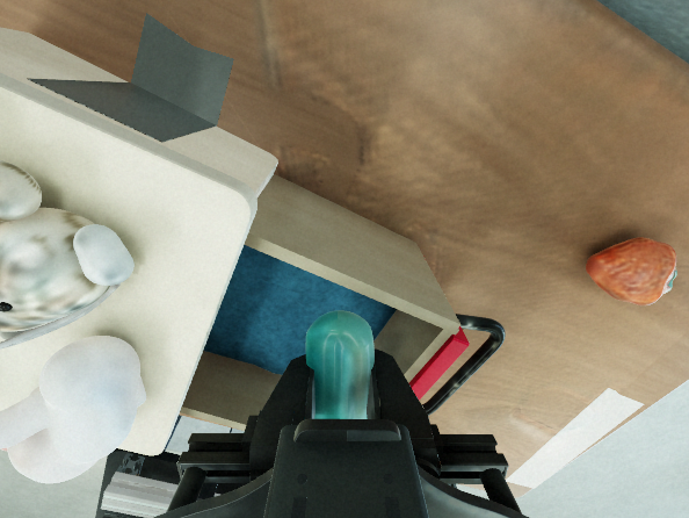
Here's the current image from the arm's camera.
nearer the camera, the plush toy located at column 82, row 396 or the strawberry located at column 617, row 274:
plush toy
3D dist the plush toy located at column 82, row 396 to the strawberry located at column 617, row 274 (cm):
27
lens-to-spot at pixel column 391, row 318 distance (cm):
19
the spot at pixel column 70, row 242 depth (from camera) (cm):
8
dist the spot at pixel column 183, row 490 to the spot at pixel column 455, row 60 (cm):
21
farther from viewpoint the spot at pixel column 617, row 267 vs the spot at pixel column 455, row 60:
spot at pixel column 617, row 267
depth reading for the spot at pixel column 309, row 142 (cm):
18
